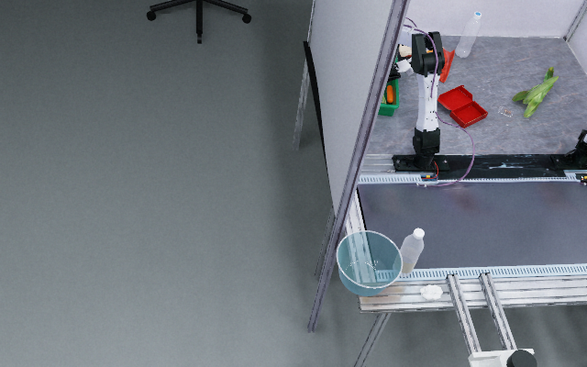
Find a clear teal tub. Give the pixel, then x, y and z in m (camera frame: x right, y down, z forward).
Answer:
(365, 255), at (0.224, 0.224, 1.861)

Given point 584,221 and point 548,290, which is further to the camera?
point 584,221

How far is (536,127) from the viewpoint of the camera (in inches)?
92.03

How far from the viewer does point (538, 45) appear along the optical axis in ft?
8.796

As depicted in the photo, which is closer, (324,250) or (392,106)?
(392,106)

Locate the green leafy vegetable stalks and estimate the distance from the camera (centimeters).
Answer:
[535,100], 238.6 centimeters

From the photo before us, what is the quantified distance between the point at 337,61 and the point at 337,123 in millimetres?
212

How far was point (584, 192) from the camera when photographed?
2155mm

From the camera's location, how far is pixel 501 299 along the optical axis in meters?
1.845

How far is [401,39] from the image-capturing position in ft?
6.837

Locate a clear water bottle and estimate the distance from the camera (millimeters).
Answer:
[467,33], 2469 millimeters

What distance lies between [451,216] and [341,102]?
0.536 metres

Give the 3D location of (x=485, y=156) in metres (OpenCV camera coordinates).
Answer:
(0.709, -0.100, 2.213)

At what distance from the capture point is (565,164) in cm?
221.1

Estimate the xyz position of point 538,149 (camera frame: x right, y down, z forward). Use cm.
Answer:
(92.7, -13.0, 226.5)

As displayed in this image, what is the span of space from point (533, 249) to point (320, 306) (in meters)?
0.825

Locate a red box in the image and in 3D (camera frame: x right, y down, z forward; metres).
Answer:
[463,101], at (0.668, -0.322, 2.353)

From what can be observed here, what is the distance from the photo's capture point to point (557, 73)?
2.566 m

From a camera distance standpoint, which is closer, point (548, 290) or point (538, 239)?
point (548, 290)

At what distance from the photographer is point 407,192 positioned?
6.770 ft

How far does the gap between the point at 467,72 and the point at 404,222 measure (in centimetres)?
87.5
